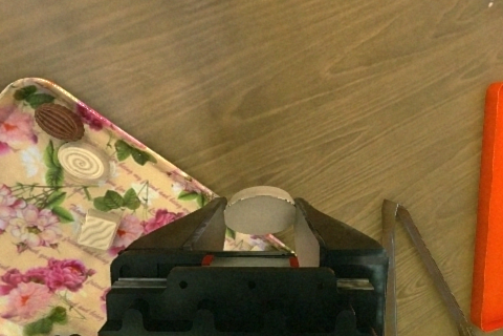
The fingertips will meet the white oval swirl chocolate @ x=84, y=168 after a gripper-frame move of 14.1 cm to the left, 1.8 cm up and 7.9 cm forward.
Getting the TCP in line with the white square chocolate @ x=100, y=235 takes 13.3 cm to the left and 3.8 cm down.
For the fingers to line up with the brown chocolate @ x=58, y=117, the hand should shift 15.5 cm to the left.
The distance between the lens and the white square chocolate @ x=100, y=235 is 28.1 cm.
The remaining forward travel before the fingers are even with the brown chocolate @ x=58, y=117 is 7.3 cm.
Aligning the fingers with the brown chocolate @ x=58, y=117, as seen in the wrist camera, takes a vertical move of 5.8 cm up.
